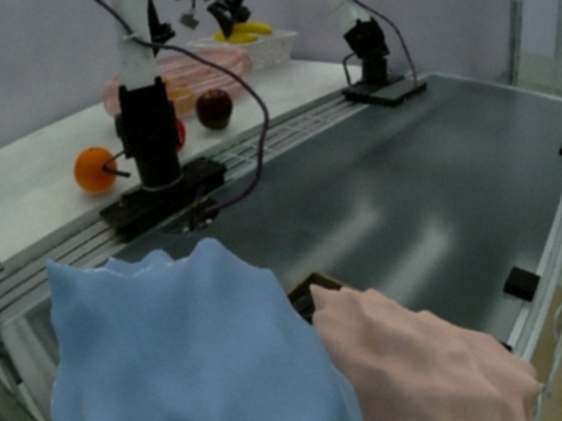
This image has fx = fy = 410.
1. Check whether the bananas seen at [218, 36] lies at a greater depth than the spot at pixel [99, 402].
yes
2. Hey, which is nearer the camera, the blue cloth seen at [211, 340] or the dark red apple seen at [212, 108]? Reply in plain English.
Of the two, the blue cloth seen at [211, 340] and the dark red apple seen at [212, 108], the one nearest the camera is the blue cloth.
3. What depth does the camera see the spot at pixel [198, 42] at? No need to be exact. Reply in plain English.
Looking through the camera, the spot at pixel [198, 42] is about 1.40 meters away.
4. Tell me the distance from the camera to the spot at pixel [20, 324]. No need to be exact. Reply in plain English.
In this image, the depth of the spot at pixel [20, 324] is roughly 0.41 meters.
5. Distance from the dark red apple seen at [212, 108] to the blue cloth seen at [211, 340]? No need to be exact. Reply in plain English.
Straight-line distance, the blue cloth seen at [211, 340] to the dark red apple seen at [212, 108]: 0.71 meters.
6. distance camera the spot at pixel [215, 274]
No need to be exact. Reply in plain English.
The range from the camera to the spot at pixel [215, 274] is 0.15 meters.
